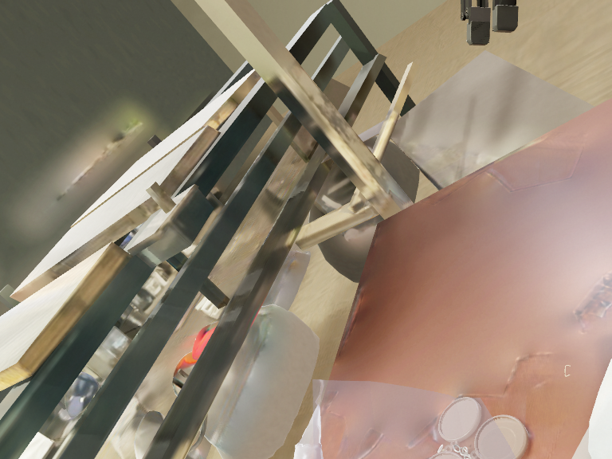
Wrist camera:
Nearer to camera: the point at (607, 370), or the point at (481, 15)?
the point at (607, 370)
Do you think the point at (473, 9) or the point at (607, 369) is closer to the camera?
the point at (607, 369)
How far from the camera would you say the point at (475, 41) is, in cm?
approximately 51.3 cm
please estimate depth for the point at (472, 41)
[cm]
approximately 51.3 cm
how far away is the point at (495, 12) from the camera in this shot
[cm]
approximately 47.0 cm
What's the length of the vector from the point at (472, 41) to the point at (607, 369), in cm?
approximately 28.4 cm
The point at (473, 9) and the point at (495, 12): distance, in cm?
approximately 4.6 cm
